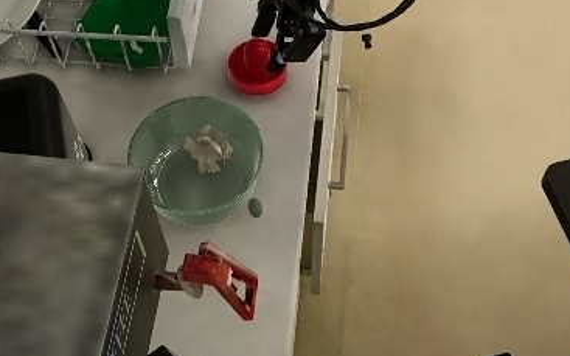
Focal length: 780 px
**Which is nearest the camera out of the spot at pixel x=56, y=150 and the spot at pixel x=48, y=2?**
spot at pixel x=56, y=150

**Depth to the spot at pixel x=250, y=3, please. In centimeters, please.**
104

**From where this photo was taken, how far away is the spot at pixel x=67, y=308, in centimeters?**
37

**does the spot at pixel x=271, y=341 exceed 100 cm in distance from the camera
(yes/no)**
No.

**Is the spot at pixel x=61, y=129 more remote from the camera than the spot at pixel x=561, y=247? (yes/no)**
No.

**Measure the straight-line distance from the spot at pixel x=561, y=247 to the spot at pixel x=56, y=150. In centimeters, please.**
134

